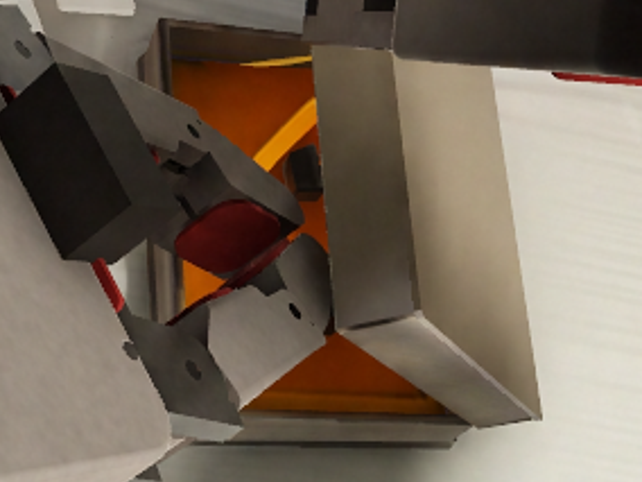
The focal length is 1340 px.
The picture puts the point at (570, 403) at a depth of 0.579 meters.
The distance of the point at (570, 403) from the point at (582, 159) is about 0.122 meters.
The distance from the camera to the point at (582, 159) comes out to 0.637 meters.
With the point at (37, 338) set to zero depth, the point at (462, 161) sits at 0.226 meters.
